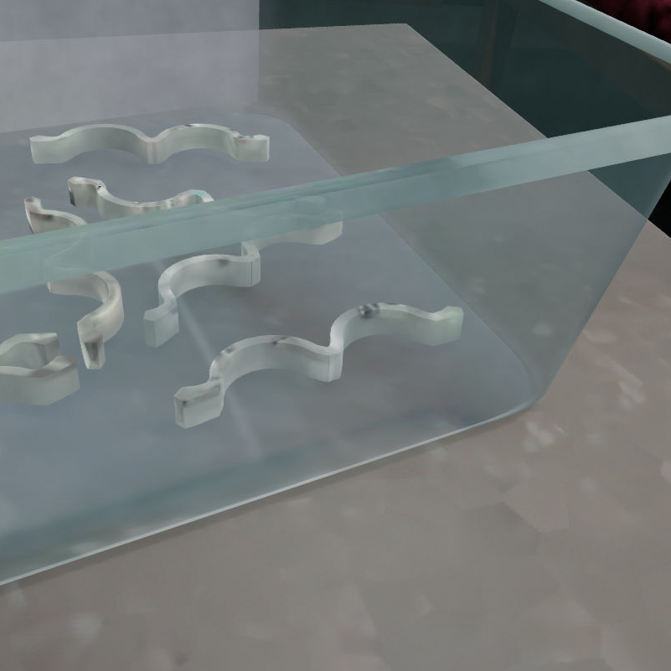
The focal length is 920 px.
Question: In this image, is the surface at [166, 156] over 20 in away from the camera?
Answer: Nope.

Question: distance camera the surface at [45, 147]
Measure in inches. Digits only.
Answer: 11.9

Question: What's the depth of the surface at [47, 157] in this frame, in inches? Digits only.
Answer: 12.0

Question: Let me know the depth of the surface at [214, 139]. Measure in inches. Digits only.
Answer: 12.6

